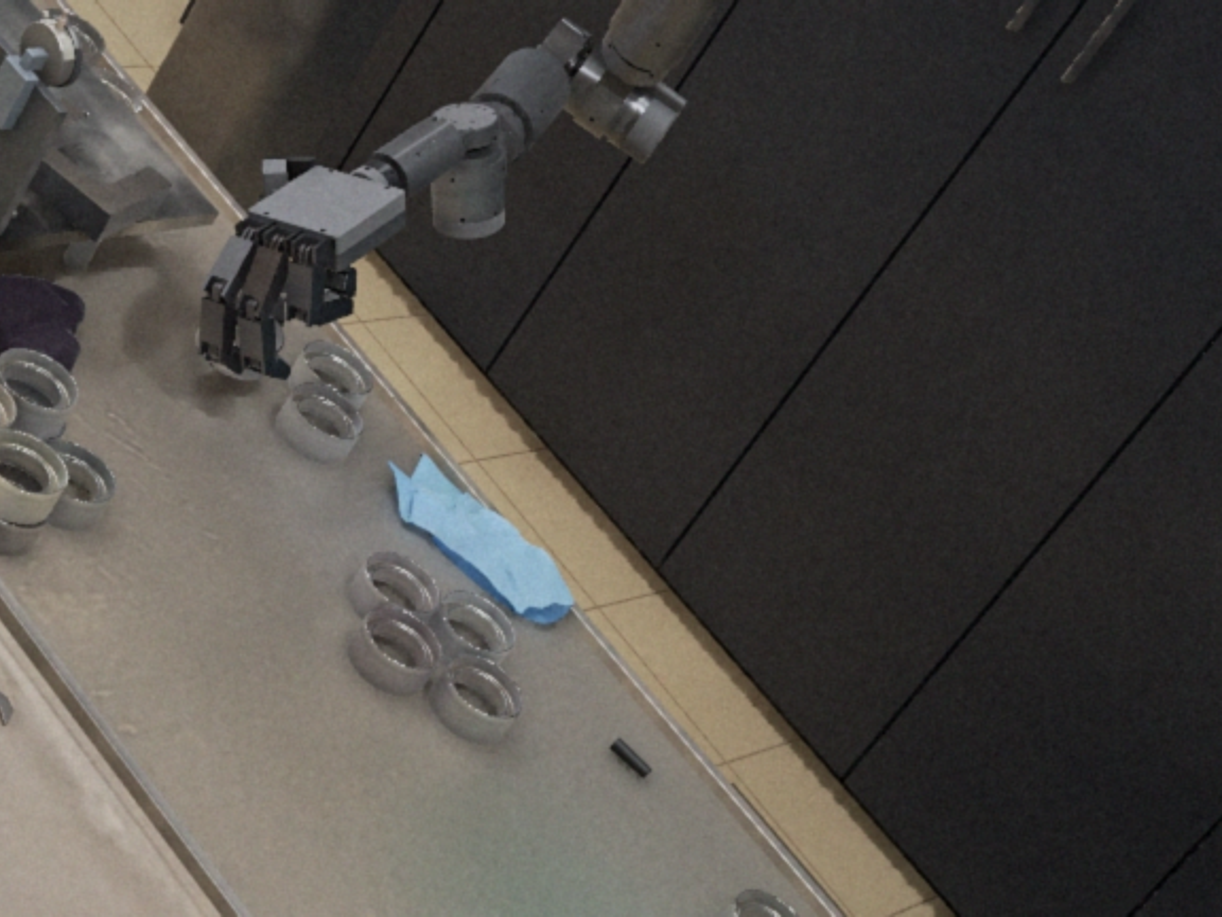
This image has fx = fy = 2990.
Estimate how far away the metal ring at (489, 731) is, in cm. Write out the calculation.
Real size ~ 6.9 cm
Edges: (441, 674), (510, 724)
Size in pixels = sqrt((510 - 441)**2 + (724 - 674)**2) = 85 px
Depth = focal length * real size / size in pixels = 2990 * 6.9 / 85 = 242.7 cm
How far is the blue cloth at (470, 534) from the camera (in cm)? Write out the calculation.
Real size ~ 19.3 cm
Edges: (392, 472), (566, 611)
Size in pixels = sqrt((566 - 392)**2 + (611 - 472)**2) = 223 px
Depth = focal length * real size / size in pixels = 2990 * 19.3 / 223 = 258.8 cm
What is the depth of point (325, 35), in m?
3.053
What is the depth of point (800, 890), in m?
2.481
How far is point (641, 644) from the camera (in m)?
4.122
